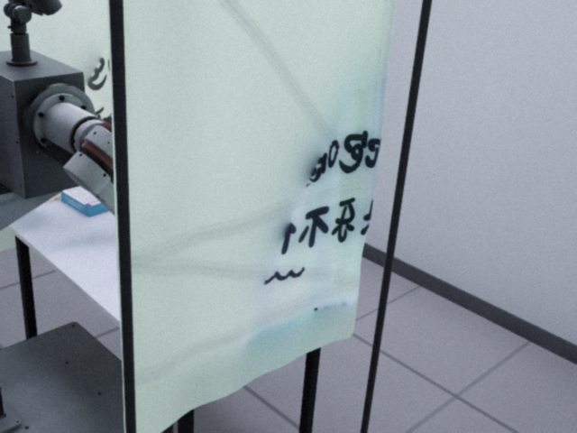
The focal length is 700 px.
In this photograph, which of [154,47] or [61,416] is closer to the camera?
[154,47]

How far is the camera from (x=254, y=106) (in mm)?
1445

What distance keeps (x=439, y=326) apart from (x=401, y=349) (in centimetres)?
28.3

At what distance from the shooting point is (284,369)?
9.235ft

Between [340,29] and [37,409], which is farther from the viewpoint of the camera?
[37,409]

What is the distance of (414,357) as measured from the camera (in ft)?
9.67

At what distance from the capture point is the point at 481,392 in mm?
2765

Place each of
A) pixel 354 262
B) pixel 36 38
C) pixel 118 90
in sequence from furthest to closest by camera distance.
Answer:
pixel 36 38 > pixel 354 262 > pixel 118 90

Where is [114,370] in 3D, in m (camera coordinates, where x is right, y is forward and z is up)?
(-0.527, 2.112, -0.464)

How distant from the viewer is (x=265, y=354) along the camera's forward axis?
5.900ft

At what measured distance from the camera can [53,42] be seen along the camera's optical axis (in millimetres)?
2166

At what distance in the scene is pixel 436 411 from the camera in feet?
8.68

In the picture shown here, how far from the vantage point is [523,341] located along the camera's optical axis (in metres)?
3.11

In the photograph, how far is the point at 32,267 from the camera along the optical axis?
340.2 centimetres

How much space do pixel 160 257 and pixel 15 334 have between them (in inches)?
69.73

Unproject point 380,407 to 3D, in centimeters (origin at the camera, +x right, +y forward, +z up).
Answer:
(34.6, 264.6, -72.1)

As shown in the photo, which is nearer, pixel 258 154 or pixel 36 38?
pixel 258 154

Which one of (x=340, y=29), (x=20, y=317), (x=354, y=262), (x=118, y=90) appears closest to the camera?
(x=118, y=90)

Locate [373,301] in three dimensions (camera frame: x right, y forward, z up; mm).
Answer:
(405, 3330, -405)

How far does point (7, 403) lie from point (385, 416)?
4.378 ft

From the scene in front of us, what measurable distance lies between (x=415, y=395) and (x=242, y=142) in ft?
5.36

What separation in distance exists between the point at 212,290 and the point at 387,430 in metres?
1.26

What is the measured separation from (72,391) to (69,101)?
0.91m
